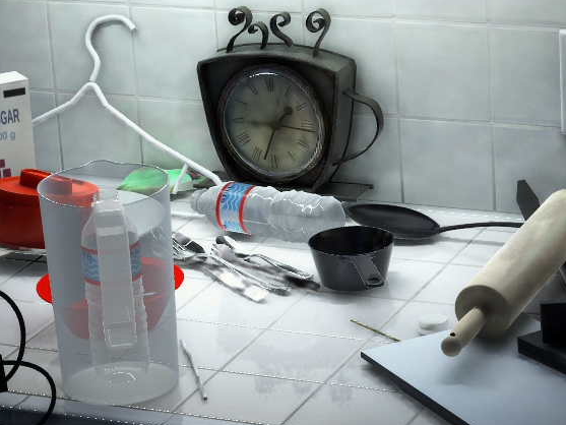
What is the distance between the translucent plastic pitcher located at (117, 307) and the black measuring cup located at (334, 251), measured point to point, in centimetres? A rough figure will do.
about 45 centimetres
the depth at the black serving spoon located at (404, 218), in centimetres? A rough figure will do.
about 276 centimetres
What's the depth of the black measuring cup located at (334, 251) in this frame, in centimetres? A rough figure will do.
about 265 centimetres
Which is closest to the camera between the translucent plastic pitcher located at (117, 307) and the clock located at (257, 96)?
the translucent plastic pitcher
